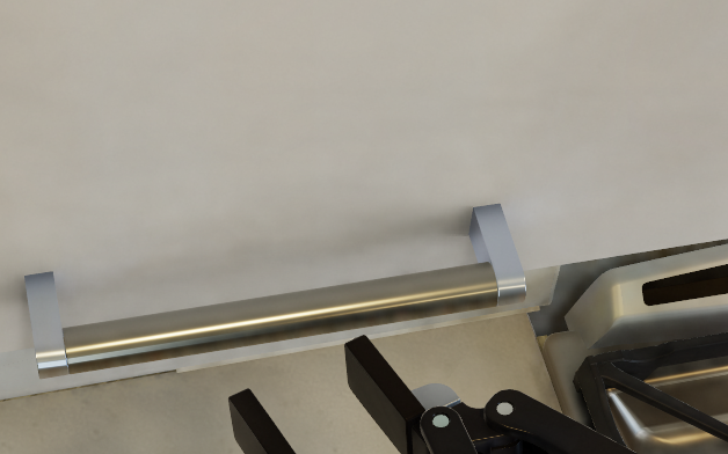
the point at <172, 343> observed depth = 0.592 m
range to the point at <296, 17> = 0.532 m
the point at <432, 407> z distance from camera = 0.520 m
